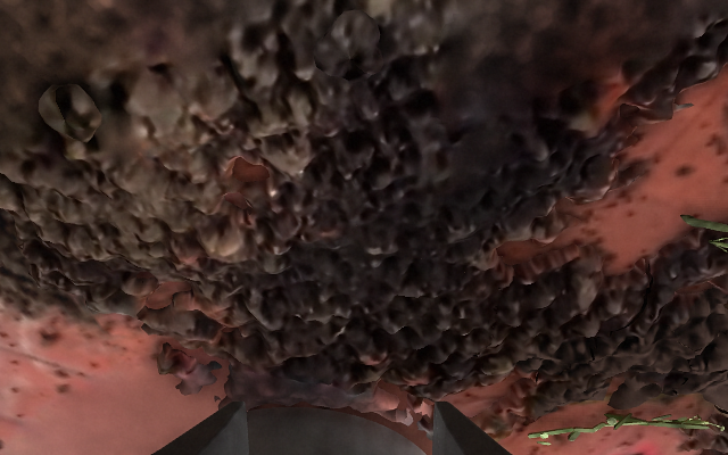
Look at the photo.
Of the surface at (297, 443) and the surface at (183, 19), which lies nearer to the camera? the surface at (183, 19)
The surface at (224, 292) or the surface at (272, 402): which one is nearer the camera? the surface at (224, 292)
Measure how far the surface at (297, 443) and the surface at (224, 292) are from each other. 73 mm
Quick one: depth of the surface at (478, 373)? 267 mm
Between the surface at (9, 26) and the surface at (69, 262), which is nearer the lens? the surface at (9, 26)
